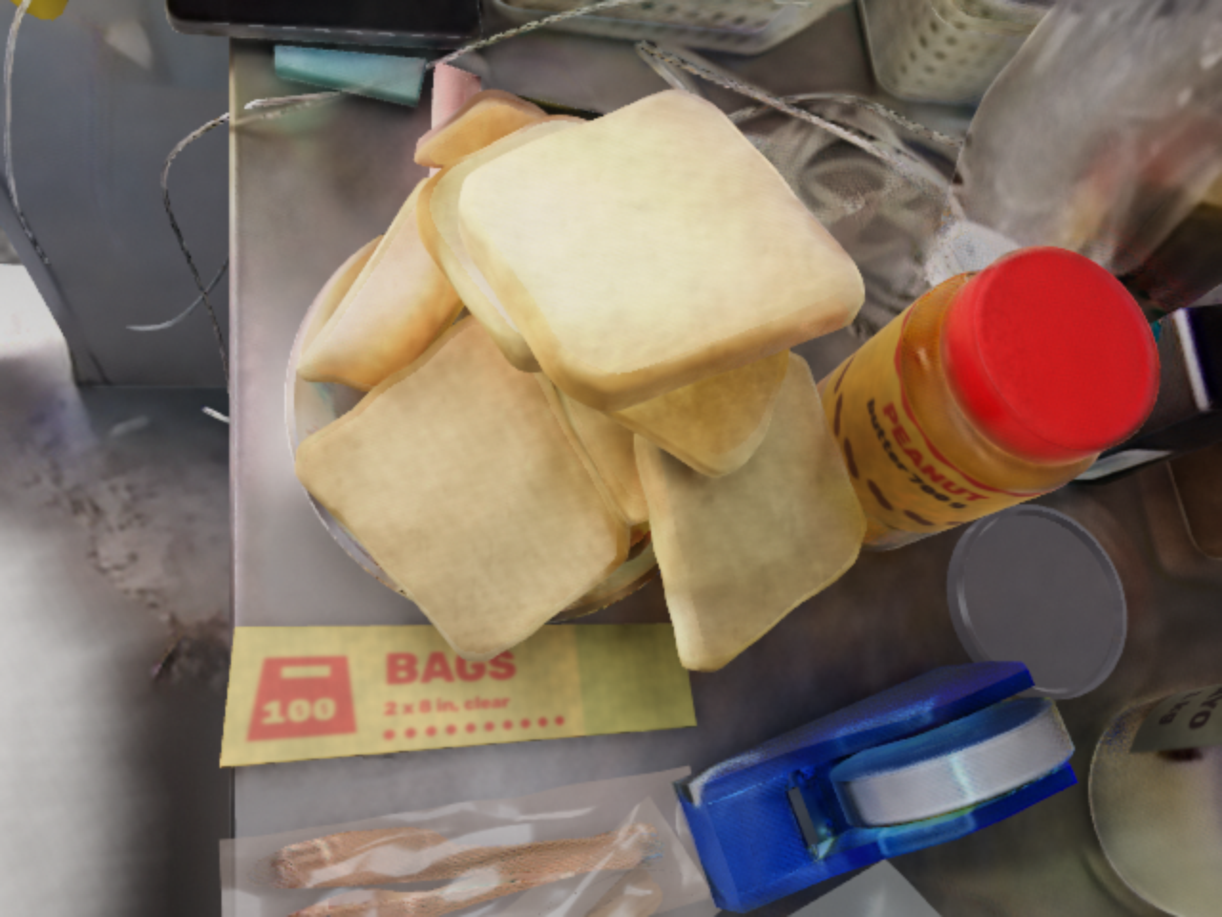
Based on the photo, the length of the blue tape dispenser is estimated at 15.0cm.
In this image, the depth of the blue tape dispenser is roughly 41.1cm.
